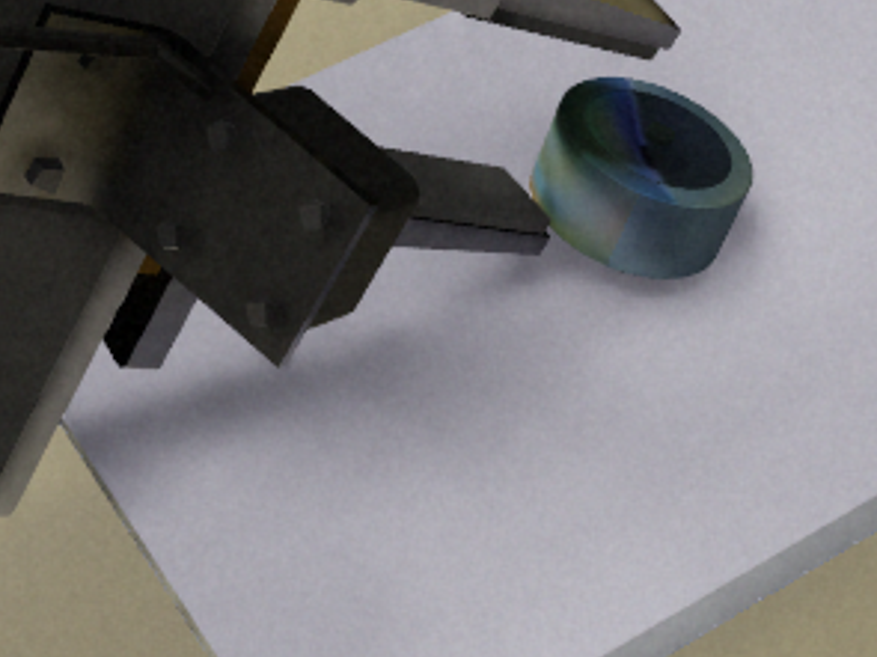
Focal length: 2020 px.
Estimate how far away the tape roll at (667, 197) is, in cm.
35.5
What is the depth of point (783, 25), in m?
0.407
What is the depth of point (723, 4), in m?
0.411
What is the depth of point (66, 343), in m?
0.287
